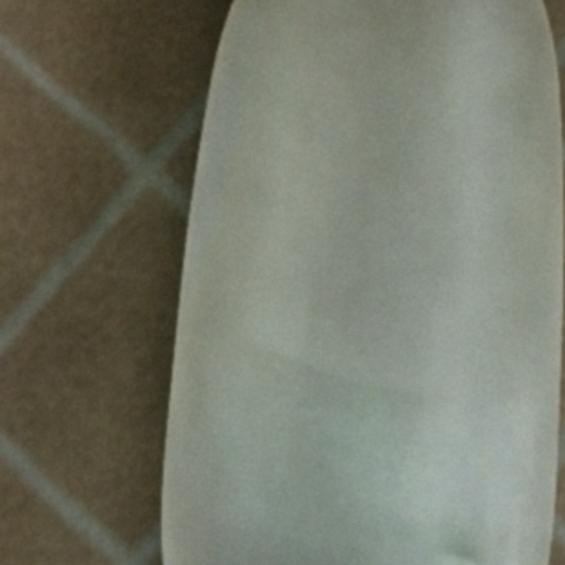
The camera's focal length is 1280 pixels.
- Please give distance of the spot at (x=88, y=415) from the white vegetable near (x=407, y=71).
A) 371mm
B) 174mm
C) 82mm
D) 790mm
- C
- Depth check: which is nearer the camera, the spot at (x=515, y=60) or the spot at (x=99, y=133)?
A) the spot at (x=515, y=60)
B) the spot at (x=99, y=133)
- A
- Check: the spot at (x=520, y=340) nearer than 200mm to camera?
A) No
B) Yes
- B
